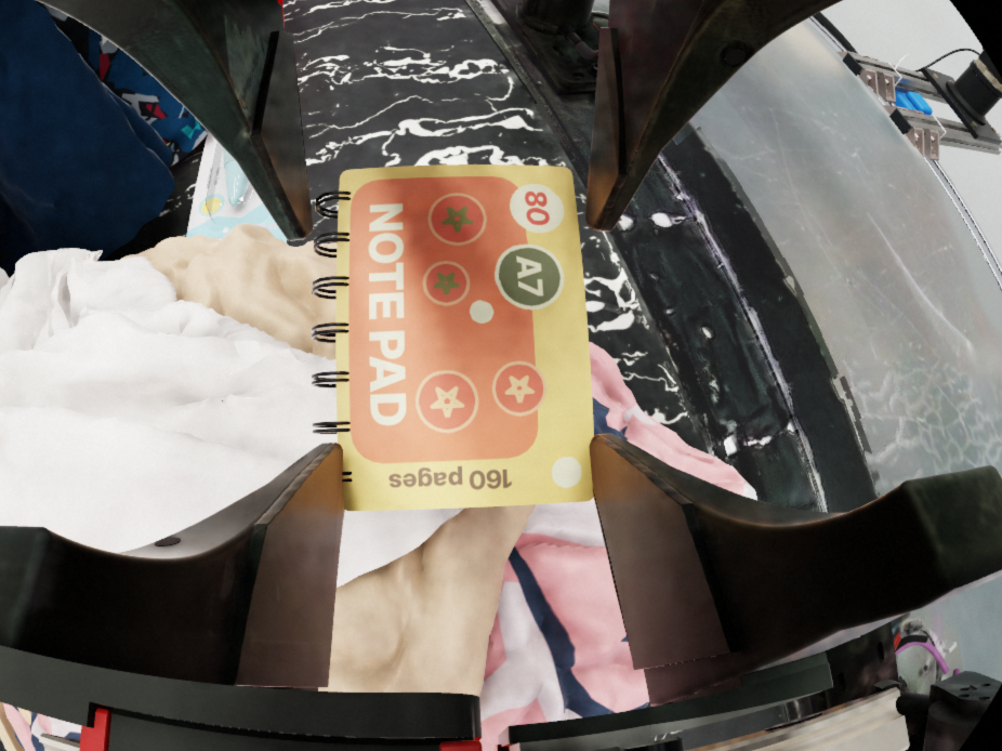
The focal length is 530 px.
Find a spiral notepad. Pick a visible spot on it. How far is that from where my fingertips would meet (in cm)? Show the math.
Where the fingertips would meet: pixel (466, 433), depth ~ 14.7 cm
Spiral notepad: pixel (493, 395), depth ~ 15.1 cm
Forward = object depth - fingertip depth = 15.1 - 14.7 = 0.4 cm
Right of the fingertips ~ 0.8 cm
Down from the fingertips ~ -1.1 cm
Straight-line distance = sqrt(forward**2 + right**2 + down**2) = sqrt(0.4**2 + 0.8**2 + (-1.1)**2) = 1.4 cm
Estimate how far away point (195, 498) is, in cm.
17.5
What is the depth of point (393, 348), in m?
0.150
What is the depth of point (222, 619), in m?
0.074
